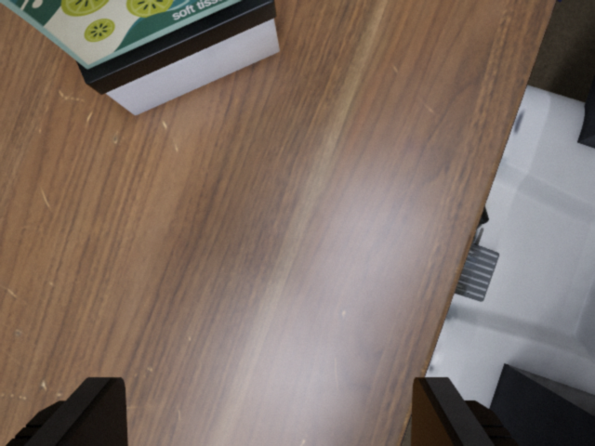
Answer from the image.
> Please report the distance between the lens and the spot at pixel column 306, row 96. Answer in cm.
39.4
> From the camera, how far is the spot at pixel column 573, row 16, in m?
1.274
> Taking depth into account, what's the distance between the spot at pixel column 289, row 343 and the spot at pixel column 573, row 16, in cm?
121.1
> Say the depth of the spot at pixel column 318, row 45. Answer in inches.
15.6
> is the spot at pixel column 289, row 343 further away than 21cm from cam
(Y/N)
Y
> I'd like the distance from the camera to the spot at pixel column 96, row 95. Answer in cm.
39.9
